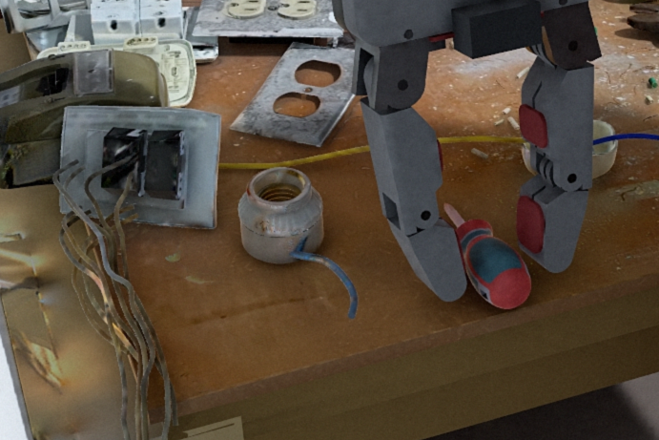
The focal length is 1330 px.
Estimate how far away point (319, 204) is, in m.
0.822
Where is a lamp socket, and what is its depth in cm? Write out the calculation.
Pixel: (280, 206)
Endpoints: (277, 167), (283, 263)
Span in the image = √((283 − 277)² + (263 − 167)²) = 96 px
Actual span ≈ 6.0 cm
Distance = focal length × actual span ÷ span in the image = 1330 × 6.0 ÷ 96 = 83.1 cm
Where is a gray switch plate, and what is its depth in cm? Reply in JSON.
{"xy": [179, 168], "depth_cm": 83.6}
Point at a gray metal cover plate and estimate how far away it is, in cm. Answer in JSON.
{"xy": [319, 128], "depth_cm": 92.8}
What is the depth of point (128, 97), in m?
0.873
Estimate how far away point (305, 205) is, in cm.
81.1
